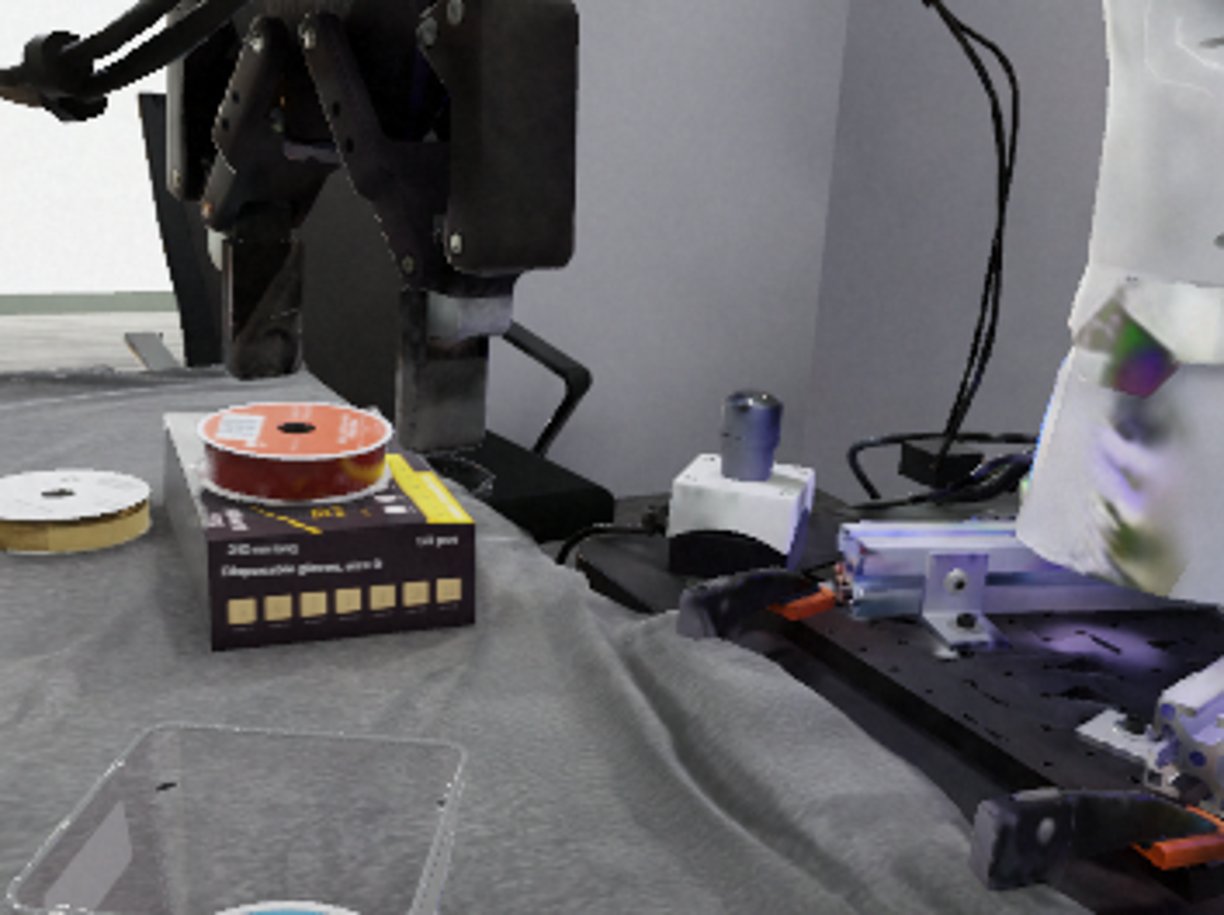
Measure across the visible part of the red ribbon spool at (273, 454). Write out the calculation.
Real size: about 8.9 cm
Opposite edges: (205, 454), (384, 454)
Size in the image = 384 - 205 = 179 px
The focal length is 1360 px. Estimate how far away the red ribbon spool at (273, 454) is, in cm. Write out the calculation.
Distance from the camera = focal length * real size / size in the image = 1360 * 8.9 / 179 = 67.6 cm
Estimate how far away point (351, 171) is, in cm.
31.0
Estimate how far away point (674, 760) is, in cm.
57.1
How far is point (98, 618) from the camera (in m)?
0.678
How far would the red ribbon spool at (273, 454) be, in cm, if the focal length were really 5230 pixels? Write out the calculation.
Distance from the camera = focal length * real size / size in the image = 5230 * 8.9 / 179 = 260.0 cm
